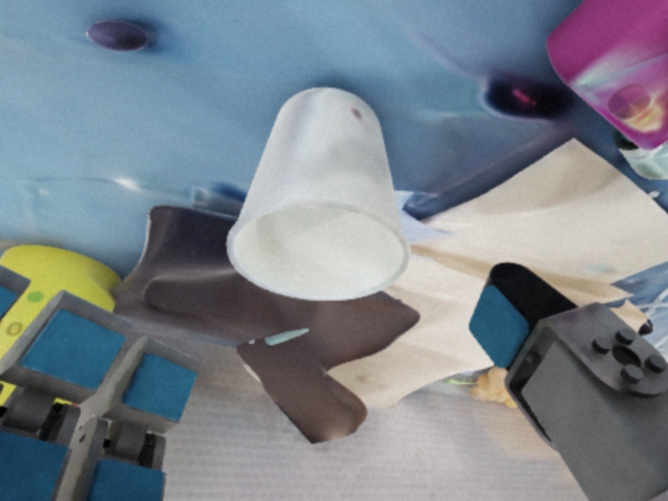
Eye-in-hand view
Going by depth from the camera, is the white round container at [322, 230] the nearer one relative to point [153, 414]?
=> Nope.
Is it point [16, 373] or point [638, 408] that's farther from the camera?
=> My answer is point [16, 373].
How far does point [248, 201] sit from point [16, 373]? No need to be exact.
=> Around 0.08 metres, point to point.
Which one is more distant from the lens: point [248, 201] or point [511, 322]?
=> Point [248, 201] is farther.
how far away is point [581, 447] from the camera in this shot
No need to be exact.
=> Point [581, 447] sits about 0.09 metres away.
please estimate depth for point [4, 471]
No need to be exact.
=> I'd say 0.10 metres.
